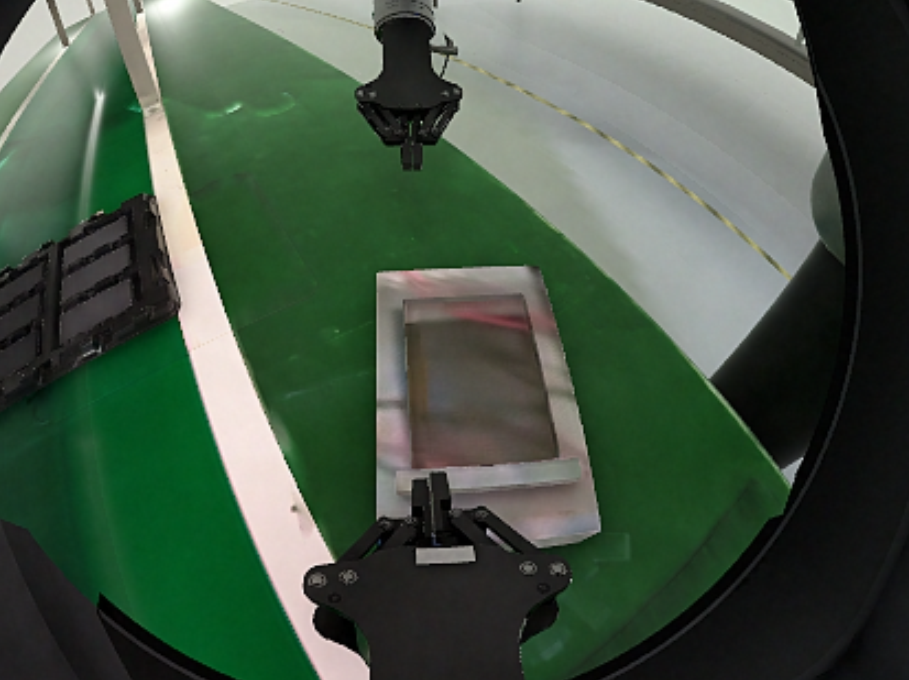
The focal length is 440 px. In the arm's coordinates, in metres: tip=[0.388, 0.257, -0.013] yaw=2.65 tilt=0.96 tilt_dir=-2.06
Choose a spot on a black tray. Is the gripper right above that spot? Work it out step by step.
Black tray: pixel (141, 232)
Spot straight below the gripper: (427, 497)
Error right in the image ≈ -0.279 m
Error up in the image ≈ 0.268 m
Image right, in the arm's axes = (cos(yaw), sin(yaw)) = (cos(2.65), sin(2.65)) = (-0.882, 0.472)
Image up, in the arm's axes = (-sin(yaw), cos(yaw)) = (-0.472, -0.882)
Move = error right · image right + error up · image up = -0.279 · (-0.882, 0.472) + 0.268 · (-0.472, -0.882) = (0.120, -0.368) m
Goal = tip + move = (0.388, 0.257) + (0.120, -0.368) = (0.508, -0.111) m
Distance to move = √(0.120² + (-0.368)²) = 0.387 m
Lined up (within 0.02 m)? 0.387 ≥ 0.02, so no
